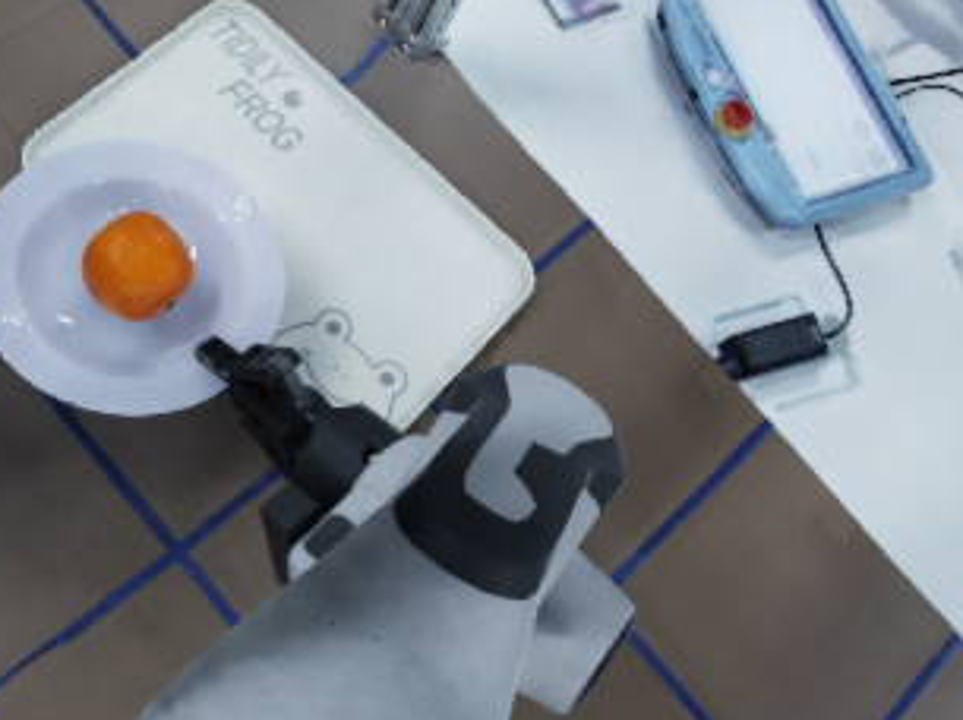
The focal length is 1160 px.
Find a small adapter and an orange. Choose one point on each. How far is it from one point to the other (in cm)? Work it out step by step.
Small adapter: pixel (803, 333), depth ≈ 113.7 cm
Orange: pixel (131, 288), depth ≈ 78.7 cm
Gap across the image ≈ 59.2 cm
Depth gap = 113.7 − 78.7 = 35.0 cm
Total distance = √(gap across the image² + depth gap²) = √(59.2² + 35.0²) = 68.8 cm
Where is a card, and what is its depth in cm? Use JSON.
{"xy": [563, 4], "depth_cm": 123.7}
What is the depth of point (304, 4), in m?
1.06
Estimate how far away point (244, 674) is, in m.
0.32
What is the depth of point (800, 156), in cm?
120.2
